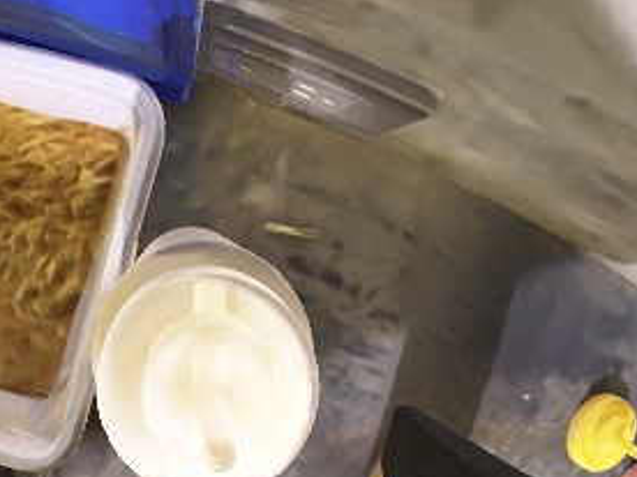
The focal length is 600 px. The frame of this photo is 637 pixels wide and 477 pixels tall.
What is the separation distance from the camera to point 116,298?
0.152m

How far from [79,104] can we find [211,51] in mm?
64

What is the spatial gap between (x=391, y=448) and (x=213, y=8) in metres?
0.173

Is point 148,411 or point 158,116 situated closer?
point 148,411

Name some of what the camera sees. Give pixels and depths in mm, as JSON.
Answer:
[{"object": "grey flat panel", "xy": [282, 54], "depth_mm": 224}]

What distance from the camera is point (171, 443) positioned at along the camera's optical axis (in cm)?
12.3

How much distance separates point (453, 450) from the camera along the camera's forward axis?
82 millimetres

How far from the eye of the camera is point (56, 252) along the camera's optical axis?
0.280 metres

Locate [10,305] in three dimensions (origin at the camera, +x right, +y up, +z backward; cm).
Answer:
(-15.0, -3.1, -26.7)

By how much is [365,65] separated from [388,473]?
6.52 inches

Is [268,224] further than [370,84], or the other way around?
[268,224]

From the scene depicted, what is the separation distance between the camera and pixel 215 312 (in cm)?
13.1

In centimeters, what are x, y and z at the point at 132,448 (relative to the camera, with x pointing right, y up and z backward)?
(-4.2, -4.8, -12.8)

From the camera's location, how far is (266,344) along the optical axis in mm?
134

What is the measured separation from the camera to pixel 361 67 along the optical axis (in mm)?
229

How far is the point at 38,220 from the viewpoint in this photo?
0.288 metres

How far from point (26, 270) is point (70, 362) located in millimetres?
63
